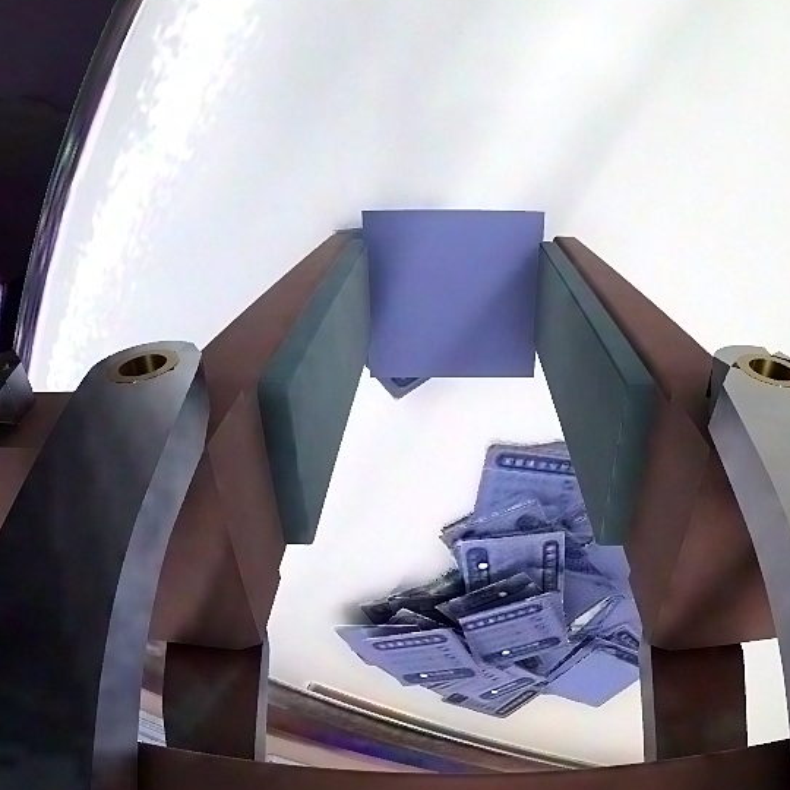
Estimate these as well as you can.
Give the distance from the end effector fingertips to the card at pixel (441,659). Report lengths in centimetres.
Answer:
13.1 cm.
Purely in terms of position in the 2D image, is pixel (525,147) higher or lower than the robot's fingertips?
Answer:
Higher.
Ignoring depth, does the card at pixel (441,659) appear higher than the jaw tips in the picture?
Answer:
No.
